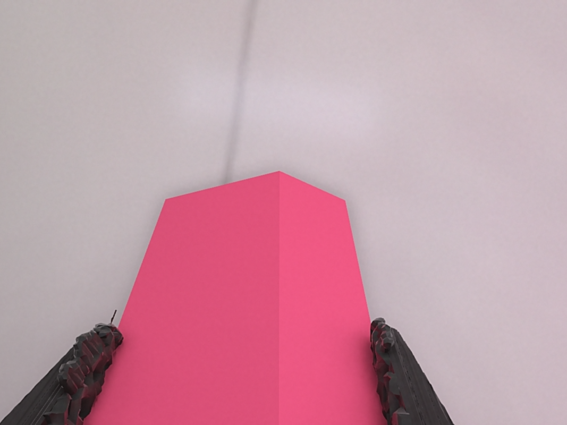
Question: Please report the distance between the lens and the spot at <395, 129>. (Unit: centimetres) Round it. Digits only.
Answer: 18

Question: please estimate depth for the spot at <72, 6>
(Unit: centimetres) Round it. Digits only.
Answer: 19

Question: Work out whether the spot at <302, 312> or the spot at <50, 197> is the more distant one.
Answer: spot at <50, 197>

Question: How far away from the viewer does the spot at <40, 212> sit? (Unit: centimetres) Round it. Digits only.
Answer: 17

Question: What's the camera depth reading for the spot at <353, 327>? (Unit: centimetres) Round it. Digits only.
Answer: 10

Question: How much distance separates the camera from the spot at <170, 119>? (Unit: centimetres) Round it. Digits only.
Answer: 18

